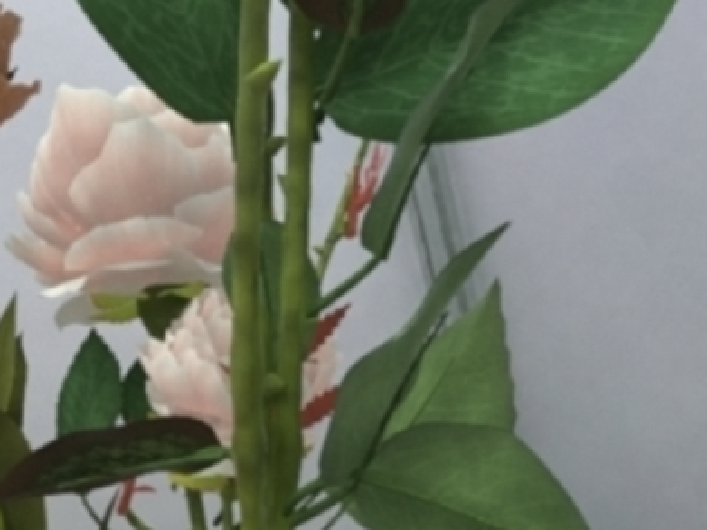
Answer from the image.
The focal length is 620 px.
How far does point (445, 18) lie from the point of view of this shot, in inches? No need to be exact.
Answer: The depth is 3 in.
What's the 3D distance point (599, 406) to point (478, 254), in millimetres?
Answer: The distance is about 431 mm.
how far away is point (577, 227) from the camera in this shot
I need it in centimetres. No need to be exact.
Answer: Approximately 43 cm.
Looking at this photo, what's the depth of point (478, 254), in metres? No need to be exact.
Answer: The camera is 0.07 m from point (478, 254).
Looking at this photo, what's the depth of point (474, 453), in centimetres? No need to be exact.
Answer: Maybe 8 cm.
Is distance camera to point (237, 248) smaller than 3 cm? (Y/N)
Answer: N.
